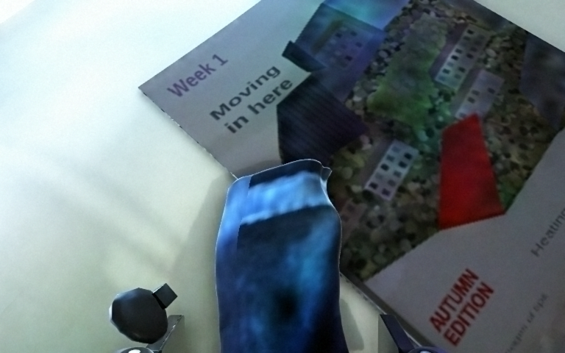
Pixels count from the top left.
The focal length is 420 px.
In its own camera frame, must the tool tip rise or drop to point straight at the spot at (37, 249)?
up

Check the distance from my fingertips to the spot at (28, 220). In cm, please.
14.9

How far must the end effector move forward until its tips are level with the spot at (209, 68)? In cm, please.
8.0

L/R offset to the spot at (209, 68) from the tips? In cm, please. Positive means right.
-4.8

How far do I need to slide sideways to line up with the spot at (37, 249)? In cm, please. Positive means right.
-12.9

What vertical offset, in the gripper frame, lies between the spot at (209, 68) and the gripper's approach axis? In cm, please. Count up as positive.
+14.0

how far in front of the tool tip is the spot at (37, 249), along the approach
In cm, please.
2.2

